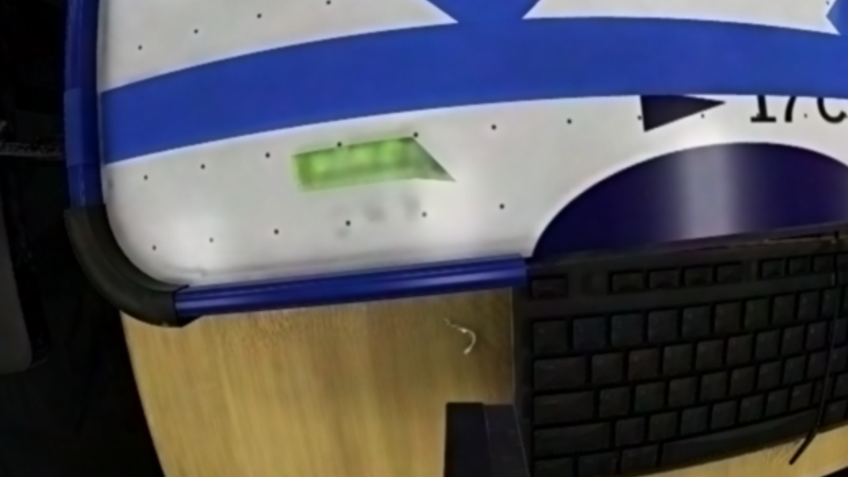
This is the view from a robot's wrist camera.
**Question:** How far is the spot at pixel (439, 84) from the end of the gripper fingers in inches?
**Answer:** Approx. 4.5 inches.

